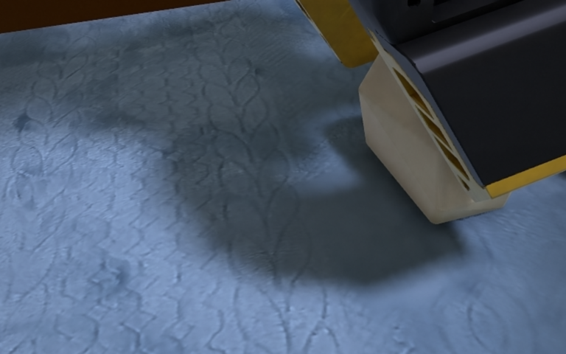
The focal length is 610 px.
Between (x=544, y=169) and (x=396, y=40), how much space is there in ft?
0.151

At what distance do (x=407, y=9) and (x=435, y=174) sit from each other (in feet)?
0.271

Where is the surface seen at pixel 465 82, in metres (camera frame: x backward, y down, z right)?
(-0.106, -0.016, 0.032)

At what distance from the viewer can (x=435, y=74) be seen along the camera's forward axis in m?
0.104

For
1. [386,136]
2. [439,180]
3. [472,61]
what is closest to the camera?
[472,61]

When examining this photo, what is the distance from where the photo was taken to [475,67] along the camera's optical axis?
105 mm

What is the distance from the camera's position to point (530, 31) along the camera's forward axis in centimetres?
10.5

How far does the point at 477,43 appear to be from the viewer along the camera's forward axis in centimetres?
10.4

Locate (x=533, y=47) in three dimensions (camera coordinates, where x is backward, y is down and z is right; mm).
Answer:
(-107, -22, 44)

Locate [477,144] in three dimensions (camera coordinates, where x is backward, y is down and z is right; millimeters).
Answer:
(-116, -6, 37)

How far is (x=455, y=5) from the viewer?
109 millimetres

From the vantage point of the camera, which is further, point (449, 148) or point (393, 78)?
point (393, 78)

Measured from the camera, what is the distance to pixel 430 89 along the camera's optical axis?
105 mm

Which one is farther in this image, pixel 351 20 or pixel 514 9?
pixel 351 20

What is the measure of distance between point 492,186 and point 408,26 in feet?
0.132

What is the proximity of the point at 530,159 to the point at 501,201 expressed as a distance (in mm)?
68

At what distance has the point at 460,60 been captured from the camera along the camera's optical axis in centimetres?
10.4

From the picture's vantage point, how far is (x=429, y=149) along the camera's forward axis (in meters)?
0.175

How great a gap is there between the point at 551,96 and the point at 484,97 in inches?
0.59

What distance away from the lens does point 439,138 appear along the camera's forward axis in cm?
13.5

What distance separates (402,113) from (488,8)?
80 millimetres

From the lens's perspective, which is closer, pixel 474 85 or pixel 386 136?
pixel 474 85

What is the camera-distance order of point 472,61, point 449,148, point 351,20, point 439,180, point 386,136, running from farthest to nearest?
point 351,20, point 386,136, point 439,180, point 449,148, point 472,61
